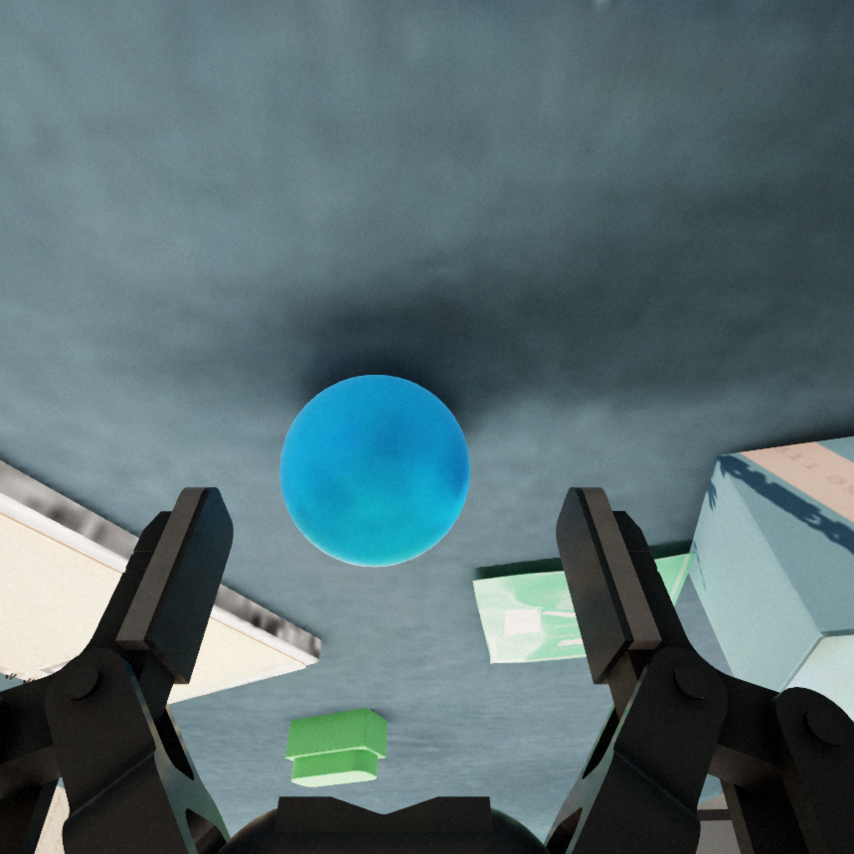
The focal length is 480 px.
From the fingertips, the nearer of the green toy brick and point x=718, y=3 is point x=718, y=3.
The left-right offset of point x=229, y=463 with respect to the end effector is 58 millimeters to the left.
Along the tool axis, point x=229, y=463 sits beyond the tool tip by 31 millimeters.
